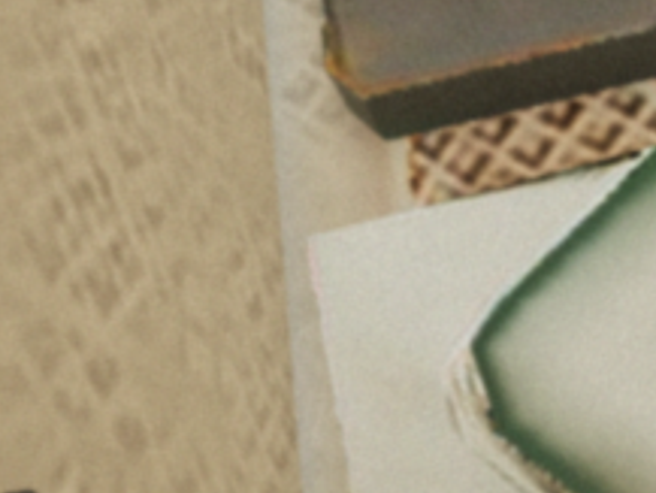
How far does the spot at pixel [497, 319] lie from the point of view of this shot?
Looking through the camera, the spot at pixel [497, 319] is about 11.2 in away.
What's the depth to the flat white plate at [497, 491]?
The camera's distance to the flat white plate at [497, 491] comes out to 10.5 in.
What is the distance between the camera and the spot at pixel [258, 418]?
The distance between the lens and the spot at pixel [258, 418] is 10.7 in.
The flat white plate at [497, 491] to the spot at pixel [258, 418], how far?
The spot at pixel [258, 418] lies at a distance from the flat white plate at [497, 491] of about 2.4 in.
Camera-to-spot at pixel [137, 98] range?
Seen from the camera, the spot at pixel [137, 98] lies at a depth of 10.0 in.
